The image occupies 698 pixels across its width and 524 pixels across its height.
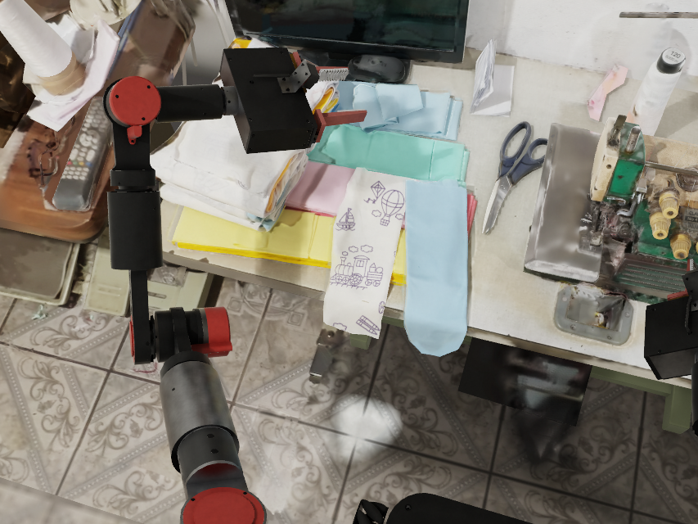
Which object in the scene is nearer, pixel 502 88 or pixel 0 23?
pixel 0 23

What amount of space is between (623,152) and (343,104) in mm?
514

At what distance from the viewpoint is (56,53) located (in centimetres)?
112.1

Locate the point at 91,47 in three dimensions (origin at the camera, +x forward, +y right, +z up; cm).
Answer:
(117.8, -40.6, 33.9)

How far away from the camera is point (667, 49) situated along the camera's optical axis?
3.499 feet

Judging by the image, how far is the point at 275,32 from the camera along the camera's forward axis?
1.275 metres

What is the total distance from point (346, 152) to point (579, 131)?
1.232 ft

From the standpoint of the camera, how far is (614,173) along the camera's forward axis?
0.940m

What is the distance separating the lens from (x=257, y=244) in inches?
45.63

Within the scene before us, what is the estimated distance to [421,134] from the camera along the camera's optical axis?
125.2 cm

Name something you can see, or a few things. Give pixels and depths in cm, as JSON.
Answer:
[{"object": "blue fabric strip", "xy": [430, 257], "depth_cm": 113.1}, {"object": "white printed fabric strip", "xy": [363, 212], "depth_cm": 116.9}, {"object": "large white thread cone", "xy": [33, 47], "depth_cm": 108.8}]

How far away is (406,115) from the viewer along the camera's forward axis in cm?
126.3

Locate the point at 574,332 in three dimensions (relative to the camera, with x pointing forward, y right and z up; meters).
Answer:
(1.086, 0.334, -0.103)

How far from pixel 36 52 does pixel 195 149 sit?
26.5cm

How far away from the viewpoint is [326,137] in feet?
4.109

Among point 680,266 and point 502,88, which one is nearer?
point 680,266

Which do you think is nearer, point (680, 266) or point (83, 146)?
point (680, 266)

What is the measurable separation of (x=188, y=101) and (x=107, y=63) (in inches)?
13.11
